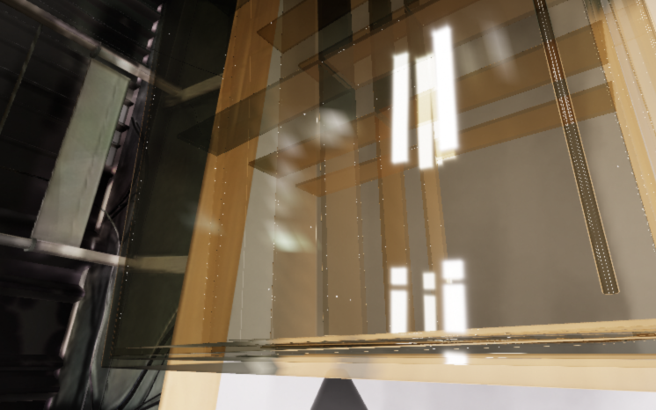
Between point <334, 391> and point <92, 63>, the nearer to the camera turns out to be point <334, 391>.
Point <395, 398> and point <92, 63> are 6 ft apart.
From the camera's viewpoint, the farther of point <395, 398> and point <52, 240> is point <52, 240>.
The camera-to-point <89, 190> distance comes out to 5 ft.
